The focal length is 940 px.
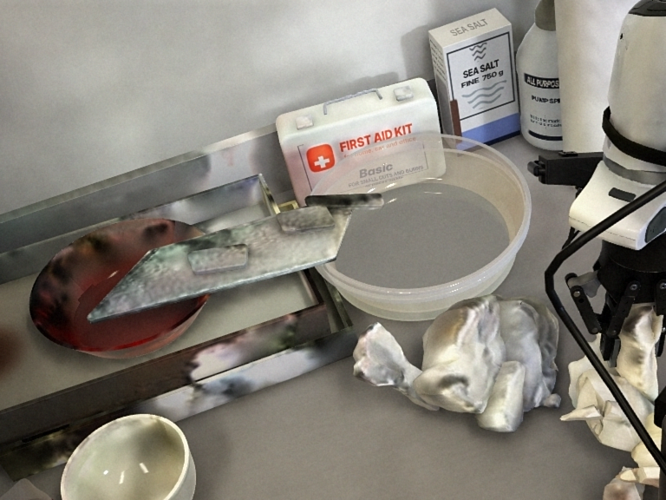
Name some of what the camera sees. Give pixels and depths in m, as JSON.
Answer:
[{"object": "sea salt box", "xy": [463, 62], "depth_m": 1.168}, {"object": "grey slab", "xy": [299, 228], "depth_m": 1.062}, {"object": "crumpled white cloth", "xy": [481, 351], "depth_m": 0.935}]

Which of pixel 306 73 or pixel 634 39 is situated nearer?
pixel 634 39

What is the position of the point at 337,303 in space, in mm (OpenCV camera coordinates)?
(5, 60, 1053)

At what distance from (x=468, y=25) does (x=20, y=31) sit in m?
0.54

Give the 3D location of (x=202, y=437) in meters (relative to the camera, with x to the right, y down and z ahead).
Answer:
(-0.139, 0.200, 1.002)

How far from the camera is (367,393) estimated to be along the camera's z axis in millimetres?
1001

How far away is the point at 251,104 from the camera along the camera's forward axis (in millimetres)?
1205

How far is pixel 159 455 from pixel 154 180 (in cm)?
39.3

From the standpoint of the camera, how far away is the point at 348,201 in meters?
1.09

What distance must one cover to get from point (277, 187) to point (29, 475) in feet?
1.60

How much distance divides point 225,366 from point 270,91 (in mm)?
381

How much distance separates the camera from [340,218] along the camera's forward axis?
1078mm

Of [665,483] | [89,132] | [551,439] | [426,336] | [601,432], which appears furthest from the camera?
[89,132]

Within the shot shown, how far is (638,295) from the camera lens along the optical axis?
2.757ft

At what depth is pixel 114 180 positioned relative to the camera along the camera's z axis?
120.8 centimetres

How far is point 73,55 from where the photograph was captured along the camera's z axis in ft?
3.61

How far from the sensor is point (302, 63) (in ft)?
3.90

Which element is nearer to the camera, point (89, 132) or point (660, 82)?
point (660, 82)
